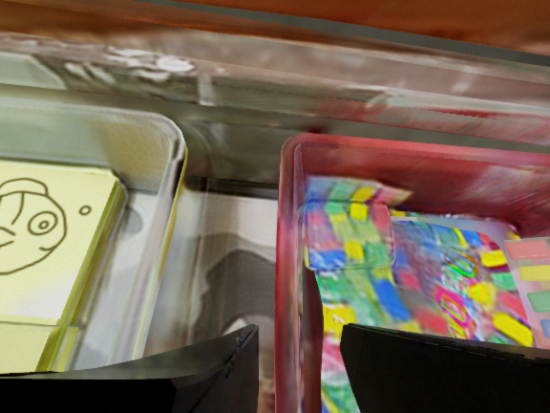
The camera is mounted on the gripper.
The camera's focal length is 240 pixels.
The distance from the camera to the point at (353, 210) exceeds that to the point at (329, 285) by 2 cm.
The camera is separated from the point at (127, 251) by 14 cm.
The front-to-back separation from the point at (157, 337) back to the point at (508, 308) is 3 cm.
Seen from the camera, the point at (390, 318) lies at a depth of 13 cm.
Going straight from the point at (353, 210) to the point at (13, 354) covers 18 cm.
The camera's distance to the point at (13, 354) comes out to 10 cm.
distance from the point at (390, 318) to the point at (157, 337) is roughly 12 cm
